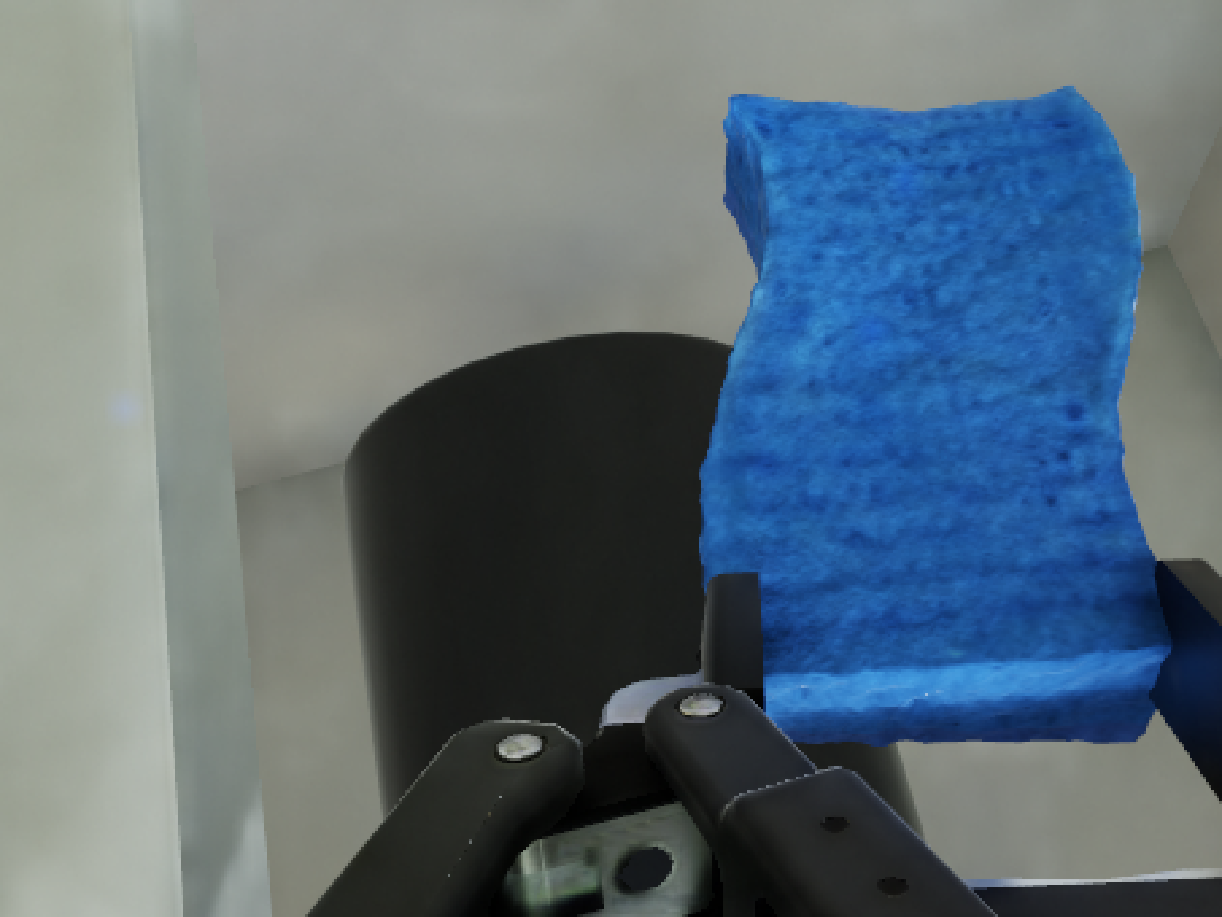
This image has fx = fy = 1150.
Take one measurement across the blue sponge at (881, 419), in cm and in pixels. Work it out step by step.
Actual size ≈ 6.2 cm
Edges: (715, 424), (1118, 414)
Apparent size = √((1118 - 715)² + (424 - 414)²) = 403 px
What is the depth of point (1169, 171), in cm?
73.6
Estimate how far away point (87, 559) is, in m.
0.127
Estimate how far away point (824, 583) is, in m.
0.167
